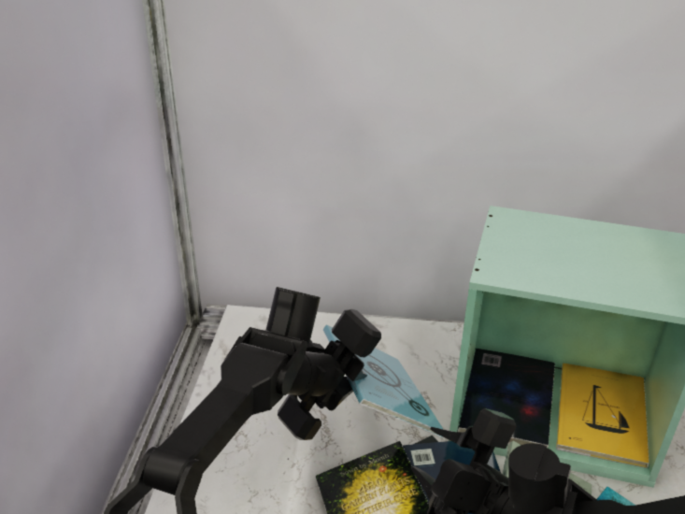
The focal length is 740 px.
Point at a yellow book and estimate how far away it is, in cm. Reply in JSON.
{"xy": [617, 432], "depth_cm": 126.6}
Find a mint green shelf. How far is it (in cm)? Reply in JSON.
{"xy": [558, 316], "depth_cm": 135.1}
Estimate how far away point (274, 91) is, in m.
1.320
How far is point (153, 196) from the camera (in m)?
1.349
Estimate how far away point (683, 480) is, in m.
1.240
